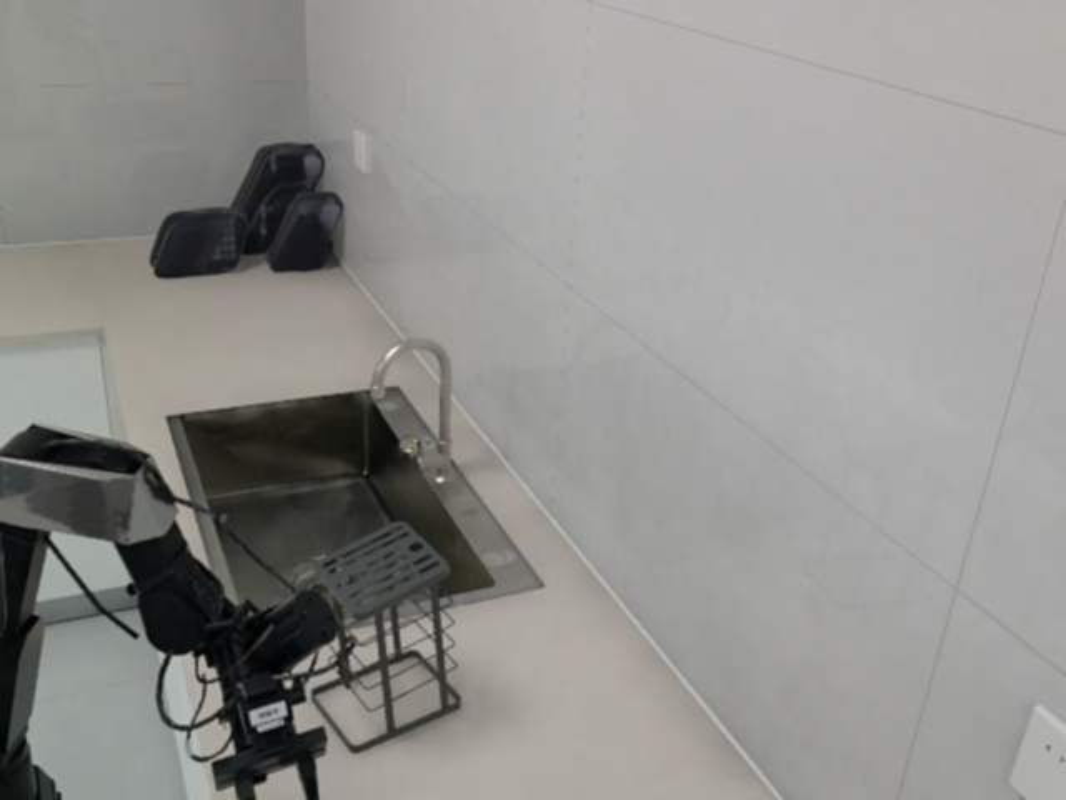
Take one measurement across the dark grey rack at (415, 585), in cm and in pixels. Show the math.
Physical span ≈ 24.6 cm
Opposite edges: (372, 533), (389, 739)
Span in pixels = √((389 - 372)² + (739 - 533)²) = 207 px
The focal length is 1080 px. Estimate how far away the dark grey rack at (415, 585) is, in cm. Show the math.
Depth = focal length · physical span / span in pixels = 1080 · 24.6 / 207 = 128.3 cm
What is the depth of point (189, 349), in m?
2.277
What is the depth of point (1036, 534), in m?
0.863
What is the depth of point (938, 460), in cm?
95.2
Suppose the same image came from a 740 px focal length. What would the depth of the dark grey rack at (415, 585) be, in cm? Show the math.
Depth = focal length · physical span / span in pixels = 740 · 24.6 / 207 = 87.9 cm
